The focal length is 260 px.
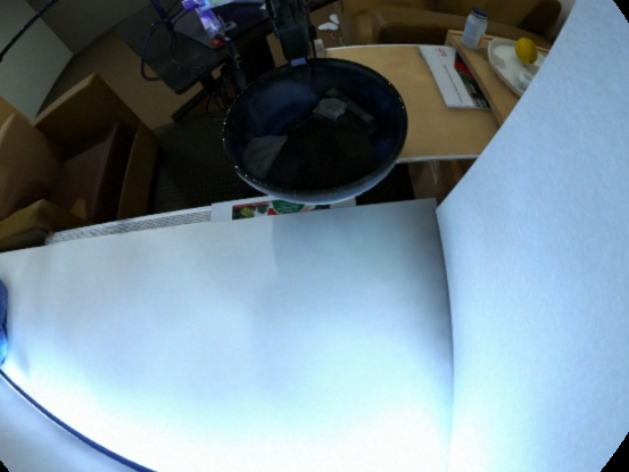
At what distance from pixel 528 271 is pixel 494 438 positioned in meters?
0.152

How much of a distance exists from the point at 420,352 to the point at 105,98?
143.8 cm

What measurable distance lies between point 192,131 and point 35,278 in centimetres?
126.5

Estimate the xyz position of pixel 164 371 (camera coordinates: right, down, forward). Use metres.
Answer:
(-0.204, 0.189, 0.290)

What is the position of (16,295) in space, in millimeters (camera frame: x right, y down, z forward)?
(-793, 171, 364)

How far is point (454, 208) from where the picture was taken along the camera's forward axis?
0.250 m

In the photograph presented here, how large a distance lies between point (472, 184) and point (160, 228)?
0.600 m

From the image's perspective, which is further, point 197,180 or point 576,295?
point 197,180

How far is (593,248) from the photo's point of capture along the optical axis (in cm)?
7.6

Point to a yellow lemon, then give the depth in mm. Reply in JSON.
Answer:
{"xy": [529, 51], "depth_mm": 362}

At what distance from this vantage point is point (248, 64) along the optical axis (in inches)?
25.23

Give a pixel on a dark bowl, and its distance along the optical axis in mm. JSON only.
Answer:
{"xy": [284, 100], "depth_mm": 297}

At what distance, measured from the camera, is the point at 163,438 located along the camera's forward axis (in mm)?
262

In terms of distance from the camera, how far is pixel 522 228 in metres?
0.138

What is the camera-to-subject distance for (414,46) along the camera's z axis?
19.69 inches

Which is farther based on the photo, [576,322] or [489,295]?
[489,295]

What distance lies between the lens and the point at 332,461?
0.240 metres

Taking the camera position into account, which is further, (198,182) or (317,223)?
(198,182)

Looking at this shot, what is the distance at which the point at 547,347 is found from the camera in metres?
0.107
